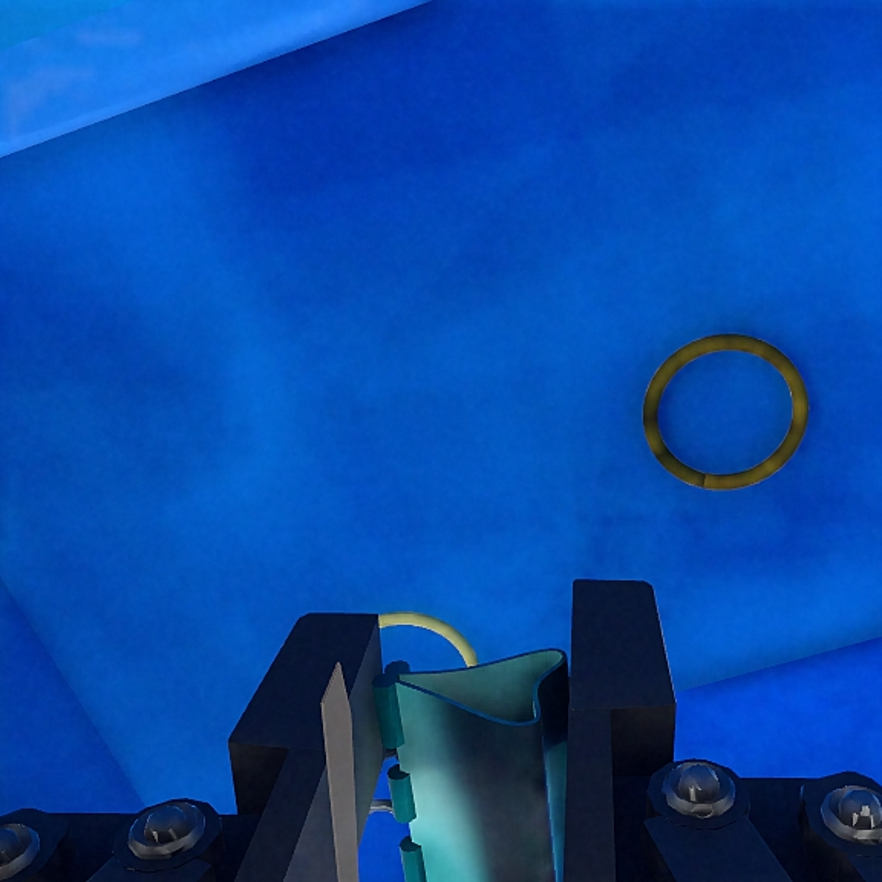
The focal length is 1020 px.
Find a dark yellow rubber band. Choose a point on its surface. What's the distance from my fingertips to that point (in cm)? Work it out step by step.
Where the fingertips would meet: pixel (477, 660), depth ≈ 9.7 cm
Dark yellow rubber band: pixel (767, 352), depth ≈ 12.3 cm
Ahead = object depth − fingertip depth = 12.3 − 9.7 = 2.6 cm
Right of the fingertips ≈ 3.2 cm
Down from the fingertips ≈ -3.1 cm
Distance = √(ahead² + right² + down²) = √(2.6² + 3.2² + (-3.1)²) = 5.2 cm
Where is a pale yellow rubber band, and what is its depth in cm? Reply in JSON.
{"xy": [437, 622], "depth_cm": 13.9}
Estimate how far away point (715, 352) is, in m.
0.126
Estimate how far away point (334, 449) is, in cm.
13.1
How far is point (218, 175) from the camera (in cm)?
11.7
